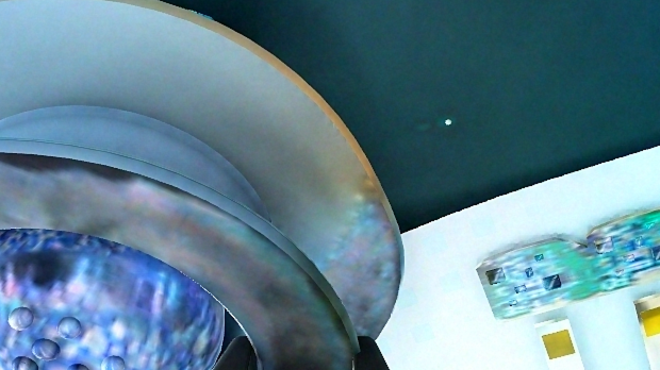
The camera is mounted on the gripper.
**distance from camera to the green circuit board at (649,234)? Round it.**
Roughly 23 cm.

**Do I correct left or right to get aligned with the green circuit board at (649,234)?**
Right.

